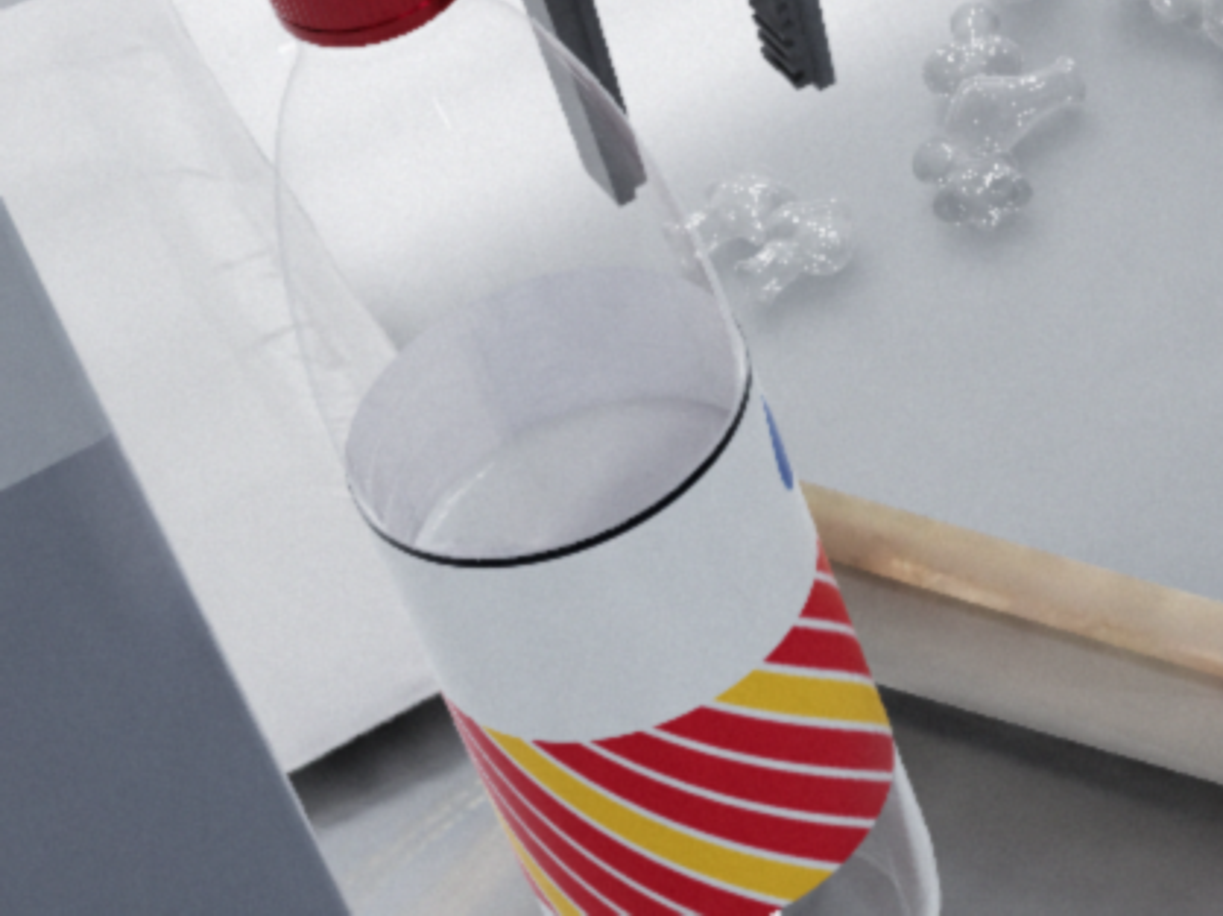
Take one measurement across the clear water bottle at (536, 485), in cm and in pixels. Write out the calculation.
Real size ≈ 6.3 cm
Endpoints: (376, 547), (766, 399)
Size in pixels = √((766 − 376)² + (547 − 399)²) = 417 px
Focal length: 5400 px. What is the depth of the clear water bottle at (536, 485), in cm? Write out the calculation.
Distance from the camera = focal length × real size / size in pixels = 5400 × 6.3 / 417 = 81.6 cm
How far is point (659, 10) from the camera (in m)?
1.115
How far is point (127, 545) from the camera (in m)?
0.569
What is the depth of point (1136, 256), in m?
1.015
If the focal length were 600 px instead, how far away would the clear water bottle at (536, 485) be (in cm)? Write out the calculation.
Distance from the camera = focal length × real size / size in pixels = 600 × 6.3 / 417 = 9.1 cm
